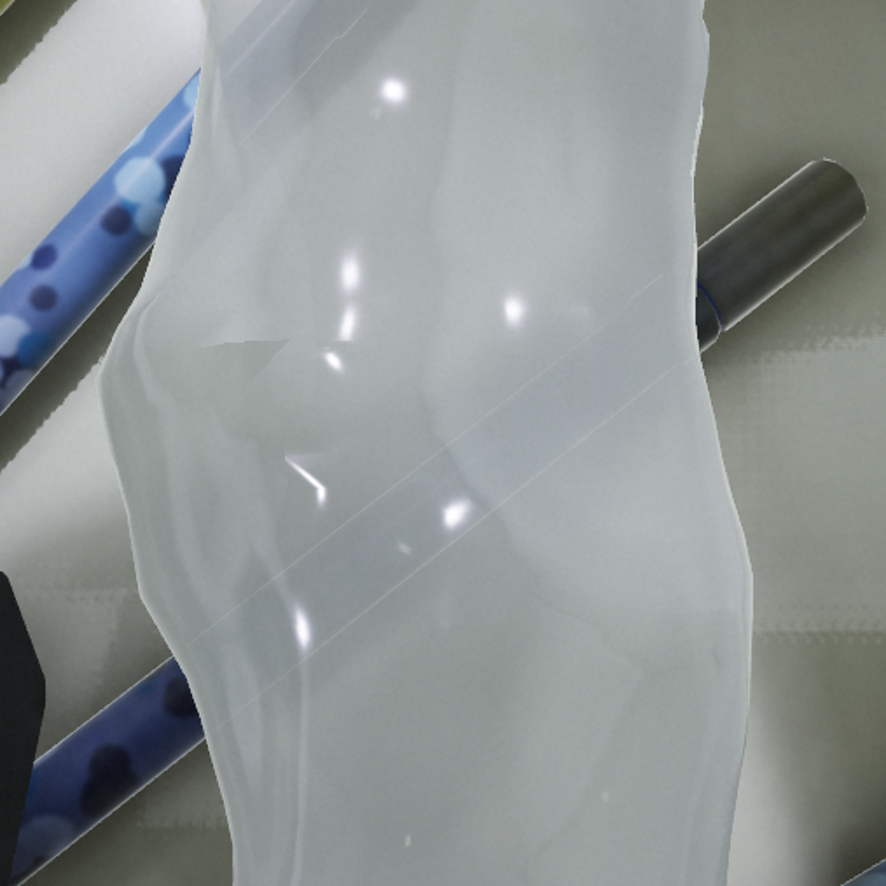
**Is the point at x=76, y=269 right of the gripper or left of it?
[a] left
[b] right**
[a] left

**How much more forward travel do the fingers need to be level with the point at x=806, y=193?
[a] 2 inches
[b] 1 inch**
[a] 2 inches

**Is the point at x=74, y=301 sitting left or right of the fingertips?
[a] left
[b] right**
[a] left

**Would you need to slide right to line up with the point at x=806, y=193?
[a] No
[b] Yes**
[b] Yes

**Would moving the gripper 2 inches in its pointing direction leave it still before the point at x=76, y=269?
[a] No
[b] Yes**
[a] No

